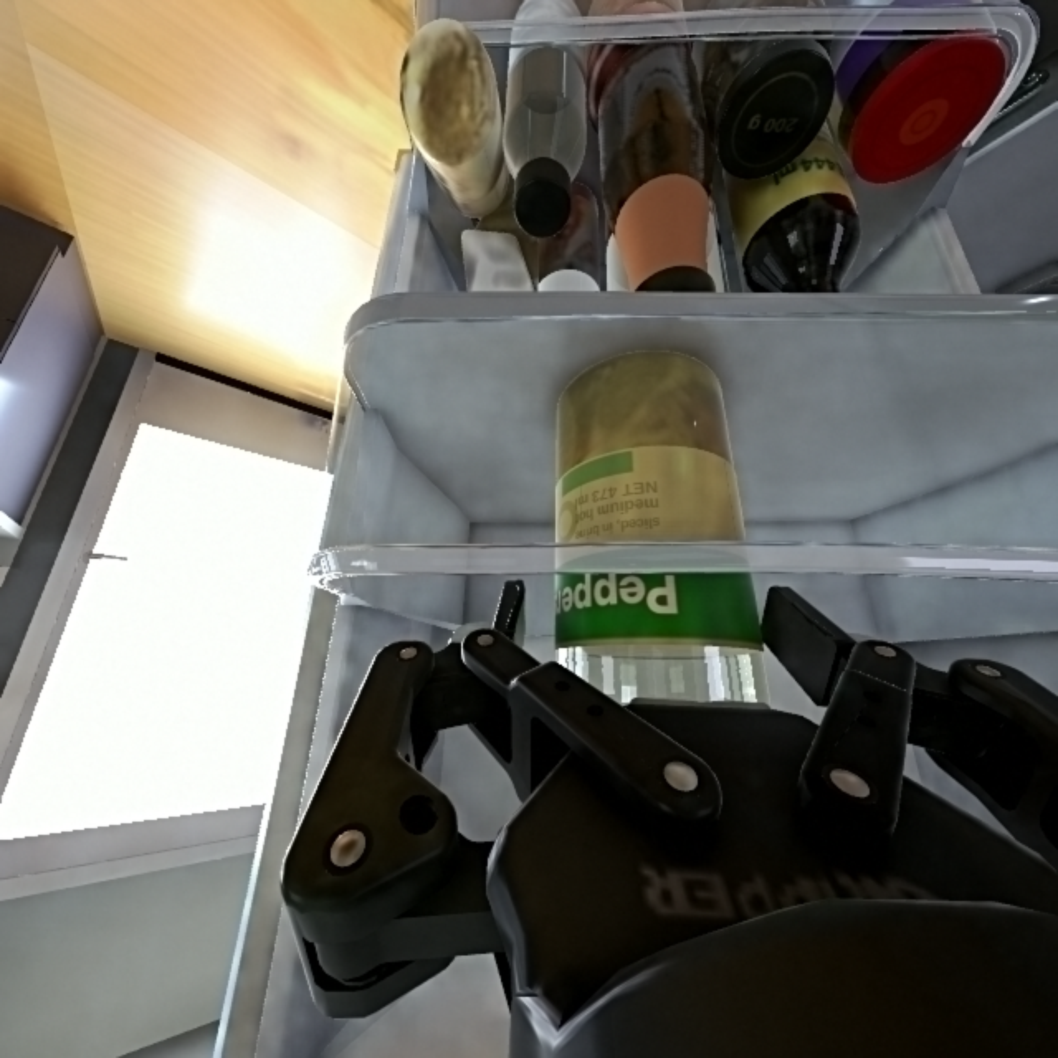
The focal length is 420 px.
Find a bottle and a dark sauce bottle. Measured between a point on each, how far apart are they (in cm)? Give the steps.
Bottle: at (541, 172), depth ≈ 20.8 cm
Dark sauce bottle: at (635, 100), depth ≈ 21.0 cm
Gap across the image ≈ 6.1 cm
Depth gap = 21.0 - 20.8 = 0.2 cm
Distance = sqrt(gap across the image^2 + depth gap^2) = sqrt(6.1^2 + 0.2^2) = 6.1 cm
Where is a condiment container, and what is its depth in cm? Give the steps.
Pixel: (452, 75)
Opposite edges: (406, 128), (500, 111)
Size in pixels = sqrt((500 - 406)^2 + (128 - 111)^2) = 96 px
Actual size ≈ 4.8 cm
Depth = focal length * actual size / size in pixels = 420 * 4.8 / 96 = 21.0 cm
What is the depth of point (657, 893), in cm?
5.6
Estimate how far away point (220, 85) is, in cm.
100.4
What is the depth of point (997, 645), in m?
0.230
